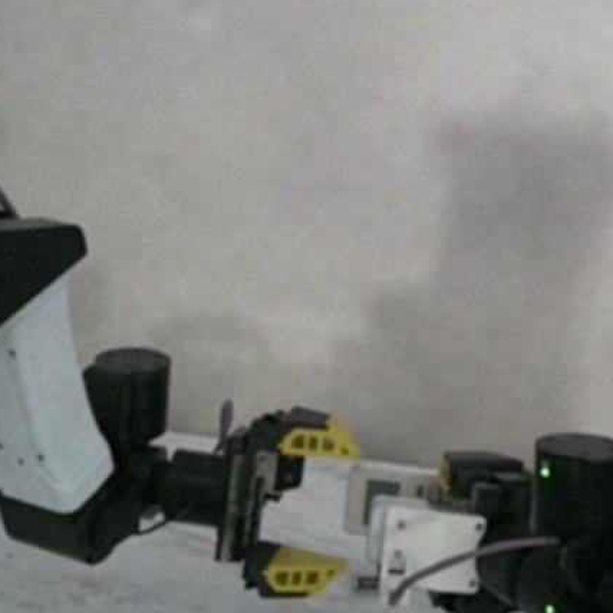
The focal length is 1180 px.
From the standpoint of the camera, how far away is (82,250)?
0.751m

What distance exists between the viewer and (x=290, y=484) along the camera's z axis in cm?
99.2

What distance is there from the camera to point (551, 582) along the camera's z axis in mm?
727

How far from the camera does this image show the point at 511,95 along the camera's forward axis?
1215mm

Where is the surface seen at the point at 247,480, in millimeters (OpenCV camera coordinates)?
(-43, 129, 887)

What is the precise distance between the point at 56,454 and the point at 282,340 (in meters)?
0.556

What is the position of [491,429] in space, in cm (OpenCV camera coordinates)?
(20.9, 13.9, 131.9)

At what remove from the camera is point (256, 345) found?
4.419 feet

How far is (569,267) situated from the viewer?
1.252m

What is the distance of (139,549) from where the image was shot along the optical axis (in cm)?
109.8

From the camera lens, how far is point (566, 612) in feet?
2.256

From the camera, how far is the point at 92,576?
1047 mm

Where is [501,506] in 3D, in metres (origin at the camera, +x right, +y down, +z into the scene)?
(0.137, 0.139, 0.819)
